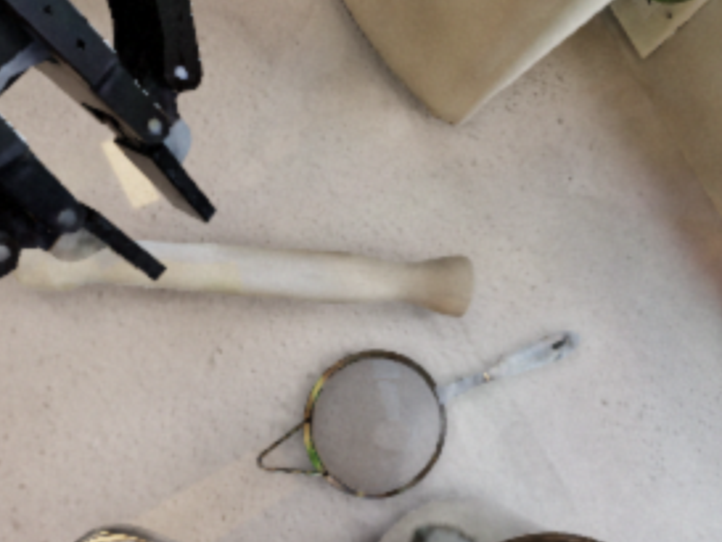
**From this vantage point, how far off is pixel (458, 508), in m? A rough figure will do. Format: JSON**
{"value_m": 0.25}

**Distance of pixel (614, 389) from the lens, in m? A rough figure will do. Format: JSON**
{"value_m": 0.33}

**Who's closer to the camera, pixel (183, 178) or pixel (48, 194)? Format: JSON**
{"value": "pixel (48, 194)"}

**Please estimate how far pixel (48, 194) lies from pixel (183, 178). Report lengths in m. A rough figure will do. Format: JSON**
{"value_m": 0.04}

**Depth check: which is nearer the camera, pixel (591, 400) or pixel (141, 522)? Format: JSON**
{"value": "pixel (141, 522)"}

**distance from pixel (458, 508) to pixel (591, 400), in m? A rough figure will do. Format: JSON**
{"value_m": 0.15}

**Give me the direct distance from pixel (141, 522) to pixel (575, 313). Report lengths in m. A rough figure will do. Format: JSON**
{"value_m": 0.34}

